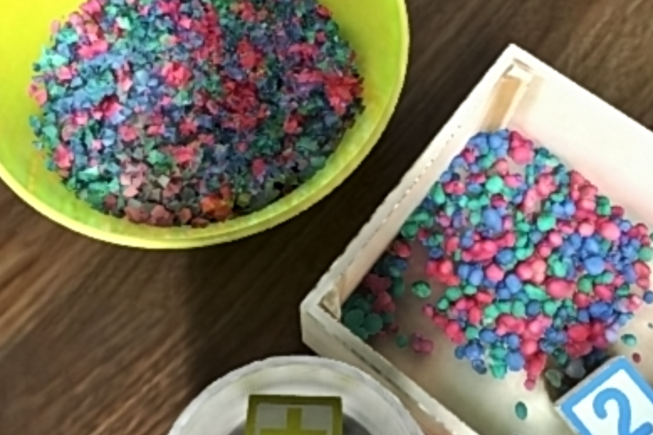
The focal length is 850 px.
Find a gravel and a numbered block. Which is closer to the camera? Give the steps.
Gravel: at (220, 118), depth ~ 35.9 cm
Numbered block: at (591, 410), depth ~ 29.4 cm
Compare the depths: 29.4 < 35.9
Closer: numbered block
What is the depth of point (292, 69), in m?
0.366
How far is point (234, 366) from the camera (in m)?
0.339
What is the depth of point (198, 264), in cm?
35.8
